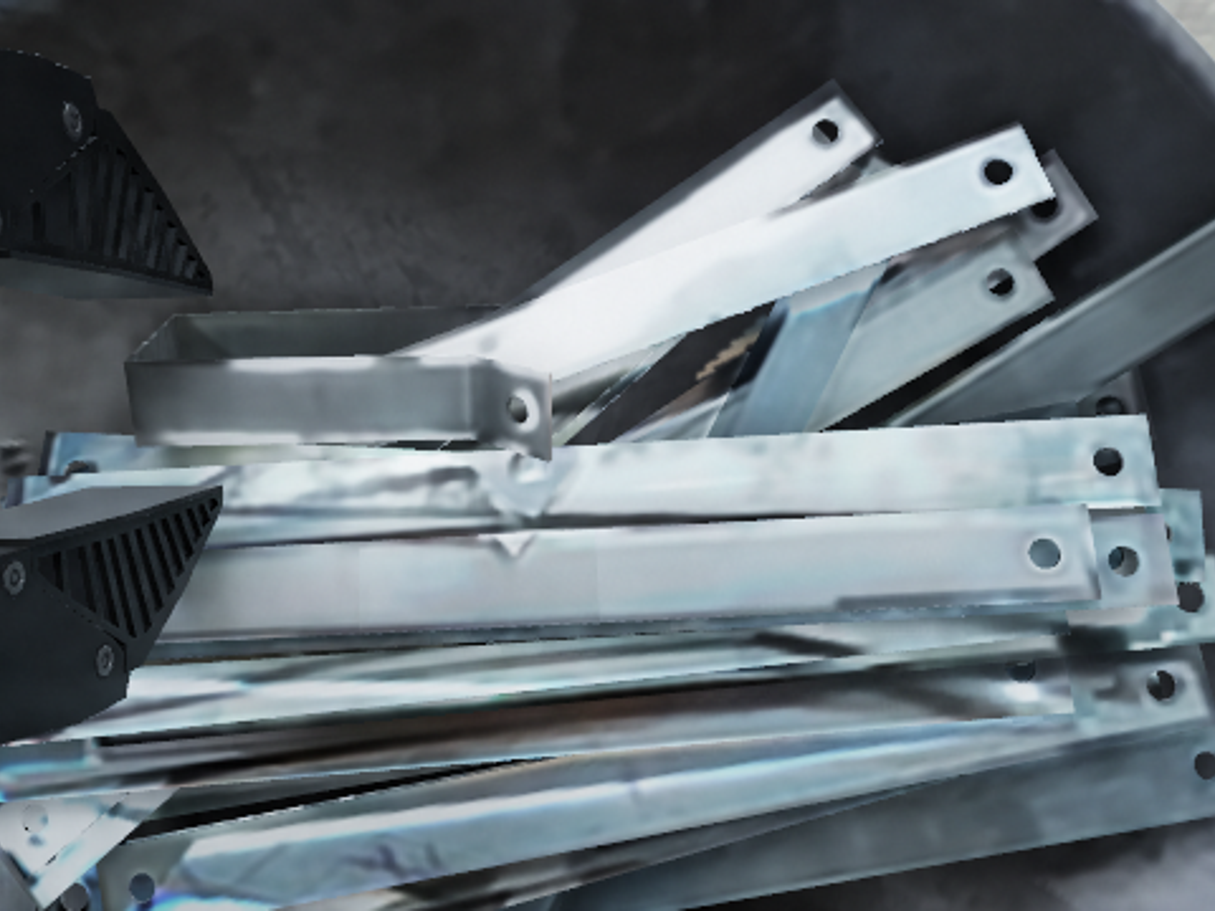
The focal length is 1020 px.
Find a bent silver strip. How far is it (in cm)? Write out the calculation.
Position in the image: (342, 370)
Edge pixels: (124, 368), (551, 384)
Size in pixels = √((551 - 124)² + (384 - 368)²) = 427 px
Real size ≈ 8.8 cm
Distance = focal length × real size / size in pixels = 1020 × 8.8 / 427 = 21.0 cm
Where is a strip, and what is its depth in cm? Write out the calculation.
Position in the image: (897, 208)
Edge pixels: (705, 235), (734, 313)
Size in pixels = √((734 - 705)² + (313 - 235)²) = 83 px
Real size ≈ 1.9 cm
Distance = focal length × real size / size in pixels = 1020 × 1.9 / 83 = 23.3 cm
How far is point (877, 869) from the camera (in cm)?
21.1
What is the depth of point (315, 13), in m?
0.236
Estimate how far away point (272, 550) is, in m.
0.207
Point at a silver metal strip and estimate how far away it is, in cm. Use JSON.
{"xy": [1145, 590], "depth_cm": 19.5}
